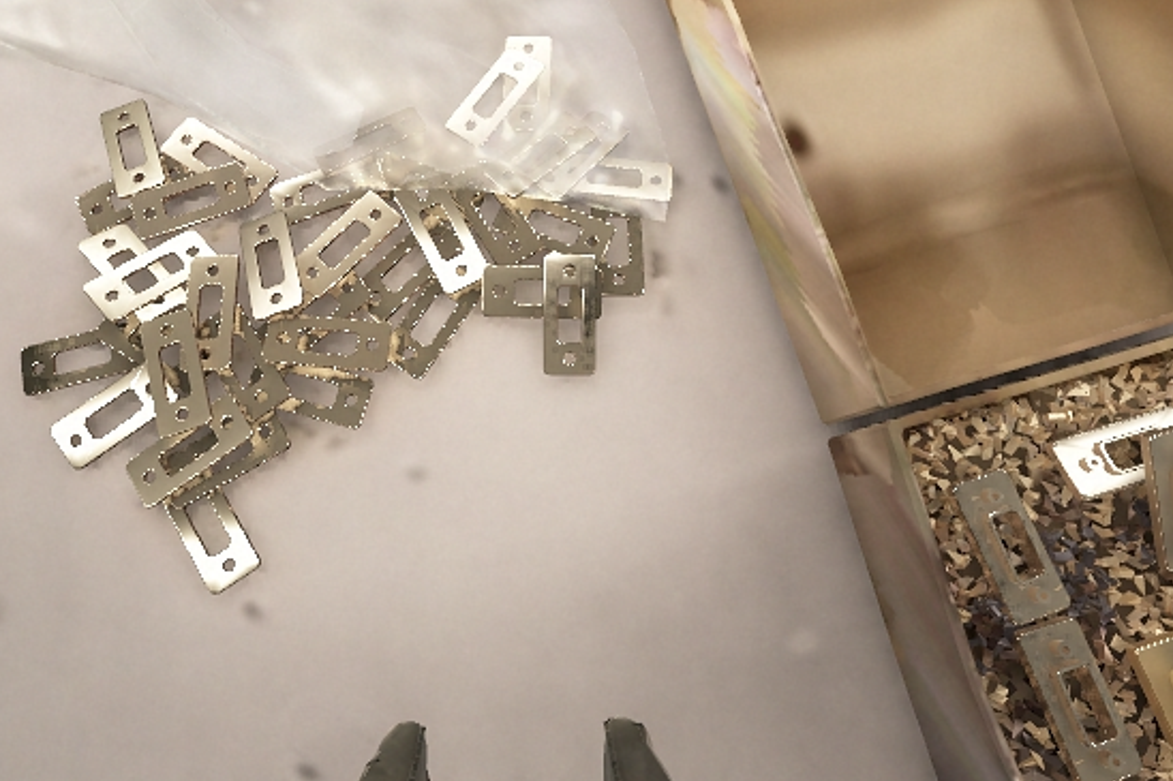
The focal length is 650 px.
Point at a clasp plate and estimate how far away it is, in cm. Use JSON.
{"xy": [979, 497], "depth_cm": 17.8}
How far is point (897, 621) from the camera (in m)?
0.175
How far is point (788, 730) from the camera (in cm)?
17.8
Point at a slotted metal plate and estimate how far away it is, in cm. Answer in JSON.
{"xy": [257, 304], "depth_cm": 19.8}
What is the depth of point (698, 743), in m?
0.178
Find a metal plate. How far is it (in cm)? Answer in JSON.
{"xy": [581, 277], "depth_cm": 20.0}
